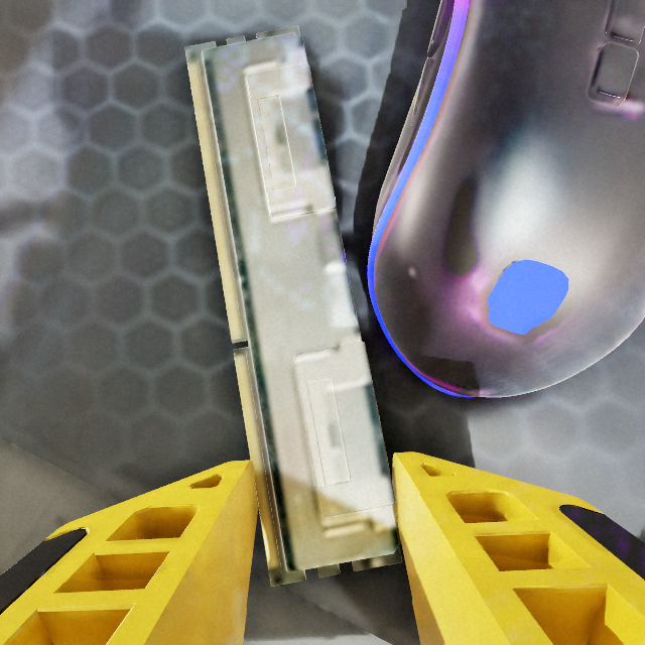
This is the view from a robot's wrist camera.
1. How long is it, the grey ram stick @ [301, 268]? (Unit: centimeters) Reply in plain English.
The object referred to as the grey ram stick @ [301, 268] is roughly 12.9 cm long.
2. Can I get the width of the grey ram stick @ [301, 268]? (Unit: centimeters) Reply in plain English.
Measured across, the grey ram stick @ [301, 268] comes to 3.0 cm.
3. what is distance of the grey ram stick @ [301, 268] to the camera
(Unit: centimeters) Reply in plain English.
The grey ram stick @ [301, 268] lies at roughly 9.6 cm from the camera.
